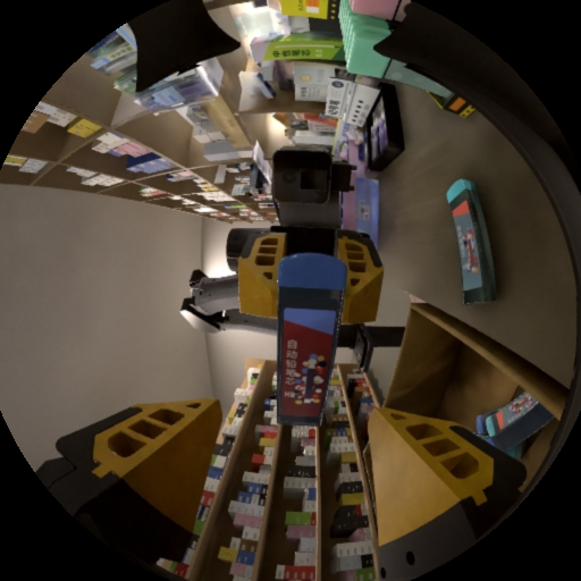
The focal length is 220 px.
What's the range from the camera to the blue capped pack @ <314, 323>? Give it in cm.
The camera is 10.1 cm from the blue capped pack @ <314, 323>.
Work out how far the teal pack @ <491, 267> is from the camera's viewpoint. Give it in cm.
Looks like 11.9 cm.
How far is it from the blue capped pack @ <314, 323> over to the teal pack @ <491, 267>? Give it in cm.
Close to 15.4 cm.
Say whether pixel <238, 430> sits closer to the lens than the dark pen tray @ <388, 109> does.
no
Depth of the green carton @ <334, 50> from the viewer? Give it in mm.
It's roughly 204 mm from the lens.
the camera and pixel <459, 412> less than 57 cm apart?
yes
